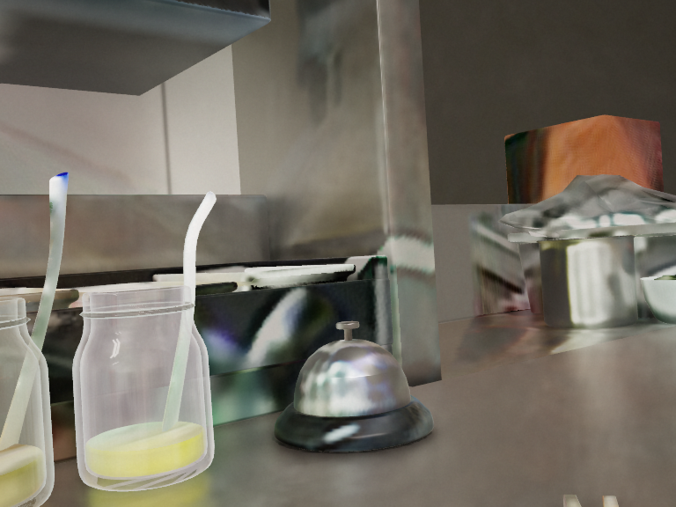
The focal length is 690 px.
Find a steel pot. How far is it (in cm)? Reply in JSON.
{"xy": [592, 286], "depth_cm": 84.3}
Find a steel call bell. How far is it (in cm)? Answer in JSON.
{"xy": [369, 415], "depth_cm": 32.6}
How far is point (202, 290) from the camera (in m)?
0.380
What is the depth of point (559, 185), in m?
1.200
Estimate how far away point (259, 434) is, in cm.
35.9
